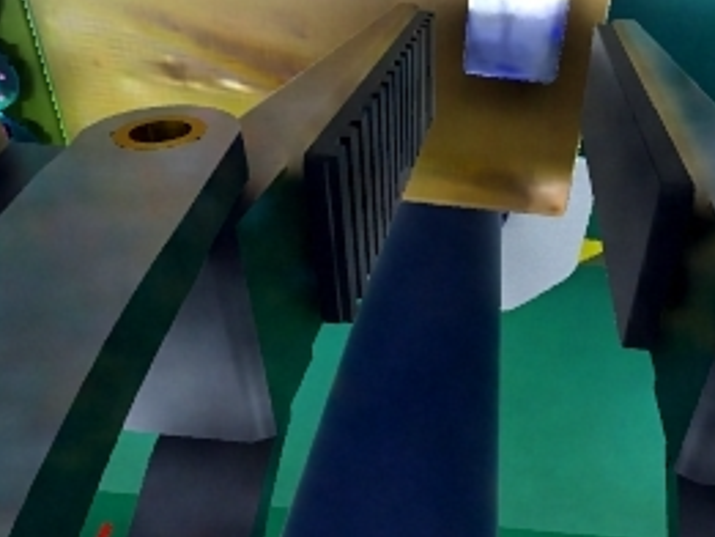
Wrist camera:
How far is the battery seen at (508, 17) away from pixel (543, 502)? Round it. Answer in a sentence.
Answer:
The distance of the battery seen at (508, 17) from pixel (543, 502) is about 64 inches.
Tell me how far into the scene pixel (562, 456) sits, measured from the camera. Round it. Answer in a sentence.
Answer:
Looking through the camera, pixel (562, 456) is about 55 inches away.
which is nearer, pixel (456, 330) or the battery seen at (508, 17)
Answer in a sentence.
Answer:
For pixel (456, 330) versus the battery seen at (508, 17), closer to the camera is the battery seen at (508, 17).
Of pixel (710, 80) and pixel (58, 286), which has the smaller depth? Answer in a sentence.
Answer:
Of pixel (710, 80) and pixel (58, 286), nearest the camera position is pixel (58, 286).
